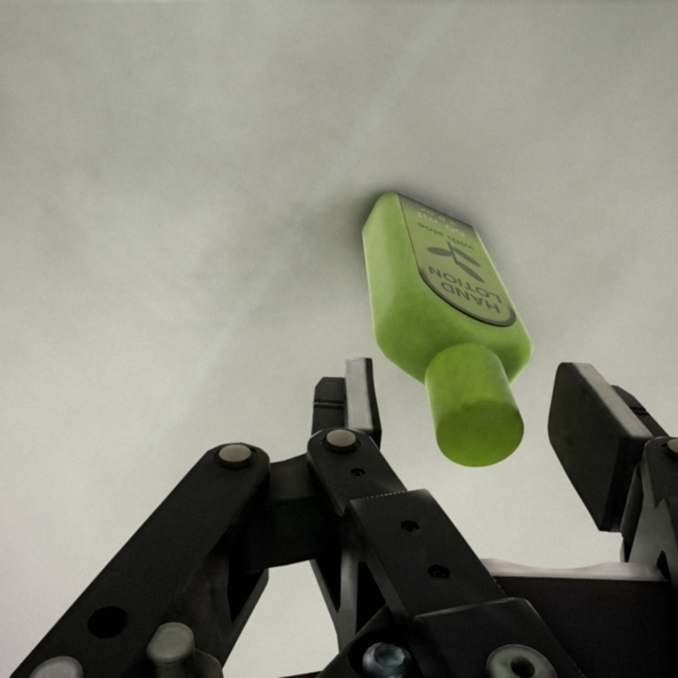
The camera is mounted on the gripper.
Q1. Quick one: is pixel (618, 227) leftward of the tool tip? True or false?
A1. false

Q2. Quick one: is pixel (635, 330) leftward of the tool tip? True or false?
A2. false

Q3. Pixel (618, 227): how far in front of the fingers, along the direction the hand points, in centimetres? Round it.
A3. I'd say 10 centimetres.

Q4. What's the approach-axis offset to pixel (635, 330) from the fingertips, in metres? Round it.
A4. 0.11 metres along the approach axis.

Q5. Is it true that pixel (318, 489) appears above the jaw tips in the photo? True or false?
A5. False.

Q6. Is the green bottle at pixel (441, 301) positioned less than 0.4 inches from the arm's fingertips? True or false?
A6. false

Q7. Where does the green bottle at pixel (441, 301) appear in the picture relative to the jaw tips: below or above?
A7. In the picture, the green bottle at pixel (441, 301) is above the jaw tips.

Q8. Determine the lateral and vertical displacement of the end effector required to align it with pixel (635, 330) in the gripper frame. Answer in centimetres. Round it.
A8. Shift 9 centimetres to the right and 3 centimetres down.

